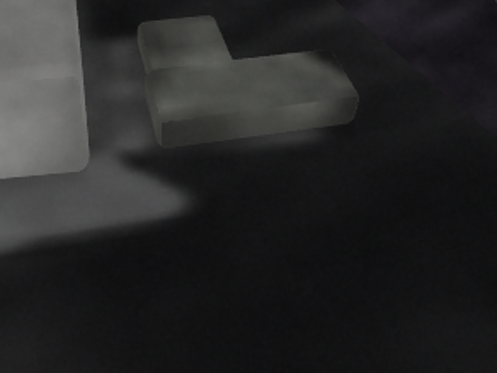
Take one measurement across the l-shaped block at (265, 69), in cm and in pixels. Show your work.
Actual span ≈ 5.5 cm
Edge pixels: (145, 86), (336, 60)
Apparent span = sqrt((336 - 145)^2 + (86 - 60)^2) = 193 px
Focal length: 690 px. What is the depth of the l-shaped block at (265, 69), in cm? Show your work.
Depth = focal length * actual span / apparent span = 690 * 5.5 / 193 = 19.7 cm
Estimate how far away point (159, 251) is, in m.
0.16
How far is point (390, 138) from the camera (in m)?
0.19
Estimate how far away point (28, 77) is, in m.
0.15
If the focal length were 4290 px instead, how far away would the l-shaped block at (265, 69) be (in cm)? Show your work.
Depth = focal length * actual span / apparent span = 4290 * 5.5 / 193 = 122.3 cm
